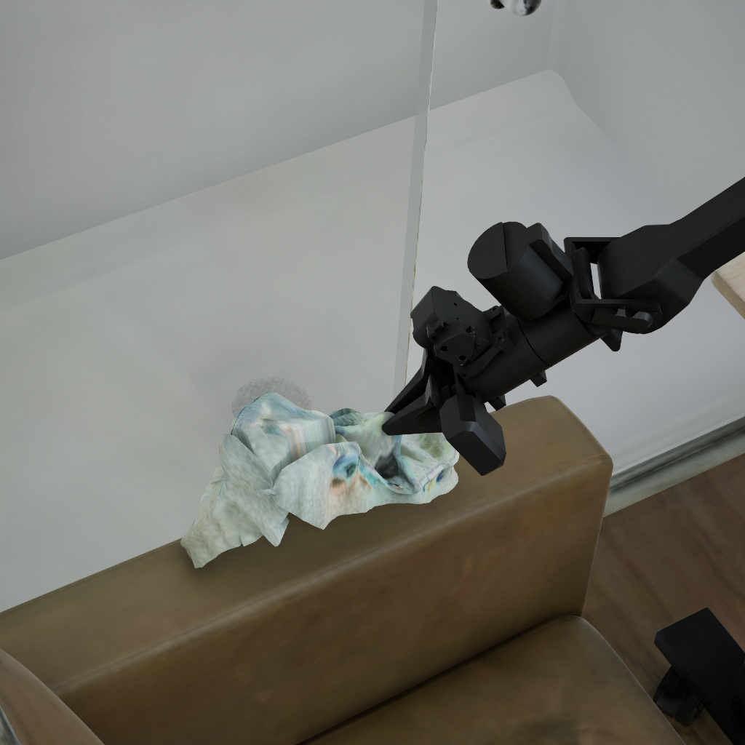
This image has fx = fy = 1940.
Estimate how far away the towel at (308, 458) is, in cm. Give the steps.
Physical size ≈ 10.7 cm
Edges: (292, 403), (327, 525)
Apparent size = √((327 - 292)² + (525 - 403)²) = 127 px
Distance = focal length × physical size / apparent size = 1940 × 10.7 / 127 = 163.4 cm
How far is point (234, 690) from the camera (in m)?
1.763
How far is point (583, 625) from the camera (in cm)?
198.8
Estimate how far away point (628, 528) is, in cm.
265.3
